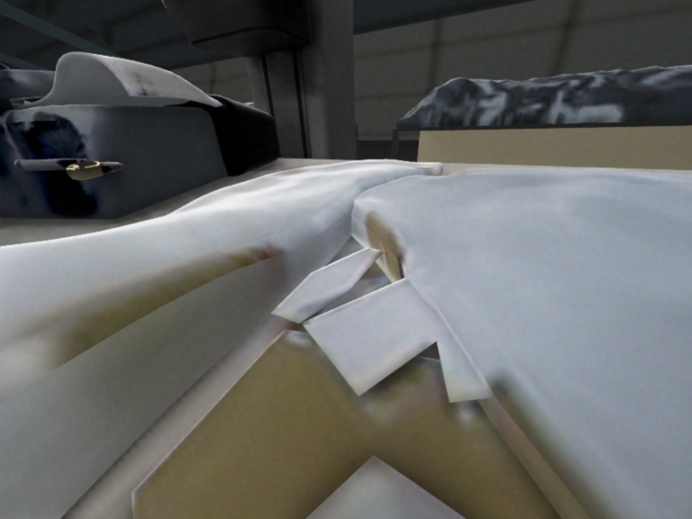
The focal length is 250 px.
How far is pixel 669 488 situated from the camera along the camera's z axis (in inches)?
1.16

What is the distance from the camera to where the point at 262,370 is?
0.058 m

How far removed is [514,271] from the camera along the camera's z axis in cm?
6.4

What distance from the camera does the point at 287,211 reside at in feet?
0.322

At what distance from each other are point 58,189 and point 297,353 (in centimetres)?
20.3

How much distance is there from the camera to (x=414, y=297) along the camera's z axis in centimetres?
7.1

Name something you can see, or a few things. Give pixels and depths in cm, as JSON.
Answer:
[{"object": "white paper slip", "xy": [298, 301], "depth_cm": 7.0}, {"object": "white paper scrap", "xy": [379, 339], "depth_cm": 5.9}, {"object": "black container", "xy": [111, 122], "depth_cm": 15.6}]

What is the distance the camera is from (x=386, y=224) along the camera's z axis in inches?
3.89

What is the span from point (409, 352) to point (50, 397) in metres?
0.061

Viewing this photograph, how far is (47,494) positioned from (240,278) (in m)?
0.045

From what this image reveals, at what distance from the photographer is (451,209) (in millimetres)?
98

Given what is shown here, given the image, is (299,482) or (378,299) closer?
(299,482)

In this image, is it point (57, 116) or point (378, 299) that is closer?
point (378, 299)

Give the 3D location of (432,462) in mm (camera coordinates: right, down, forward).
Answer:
(14, 34, 41)

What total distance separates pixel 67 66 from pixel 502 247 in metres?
0.238

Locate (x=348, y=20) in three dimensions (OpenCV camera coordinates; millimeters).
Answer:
(5, -492, 510)

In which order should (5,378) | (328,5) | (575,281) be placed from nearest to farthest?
(5,378)
(575,281)
(328,5)

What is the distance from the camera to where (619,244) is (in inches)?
2.53
